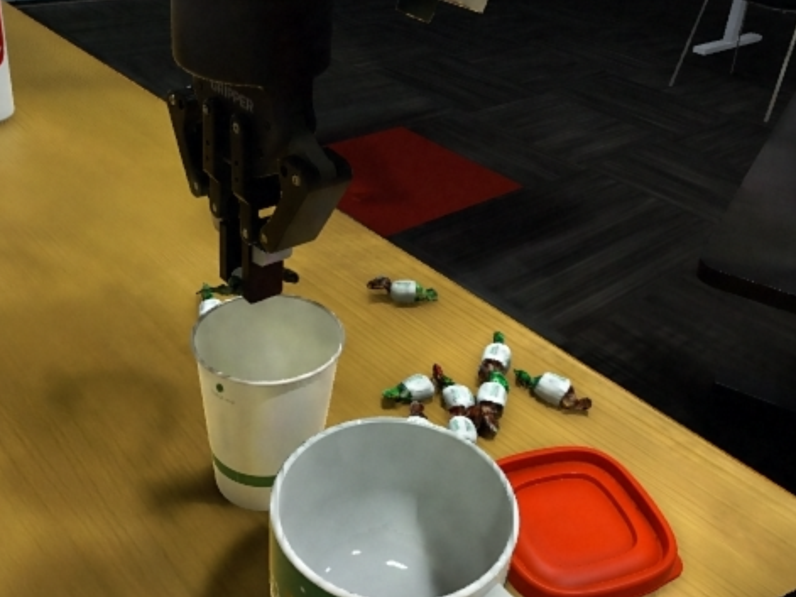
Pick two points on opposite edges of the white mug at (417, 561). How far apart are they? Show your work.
Actual size: about 11.0 cm
Edge pixels: (270, 561), (512, 561)
Apparent size = 512 - 270 = 242 px
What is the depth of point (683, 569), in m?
0.489
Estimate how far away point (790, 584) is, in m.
0.487
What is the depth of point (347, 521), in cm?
46.5
